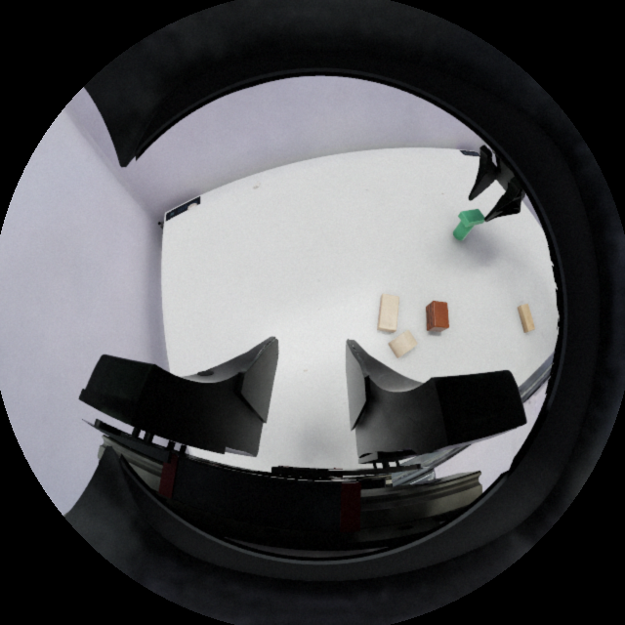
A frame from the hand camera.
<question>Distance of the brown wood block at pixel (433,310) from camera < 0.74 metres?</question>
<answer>Yes.</answer>
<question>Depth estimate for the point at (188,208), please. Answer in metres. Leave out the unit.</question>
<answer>0.48</answer>
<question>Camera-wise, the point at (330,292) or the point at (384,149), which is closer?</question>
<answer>point at (330,292)</answer>
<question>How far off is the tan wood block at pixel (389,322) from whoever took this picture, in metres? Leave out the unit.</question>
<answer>0.34</answer>
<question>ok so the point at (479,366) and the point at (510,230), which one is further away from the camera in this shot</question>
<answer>point at (510,230)</answer>
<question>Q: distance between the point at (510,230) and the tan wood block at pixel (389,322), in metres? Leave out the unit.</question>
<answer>0.49</answer>
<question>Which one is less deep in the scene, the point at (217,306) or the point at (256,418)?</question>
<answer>point at (256,418)</answer>
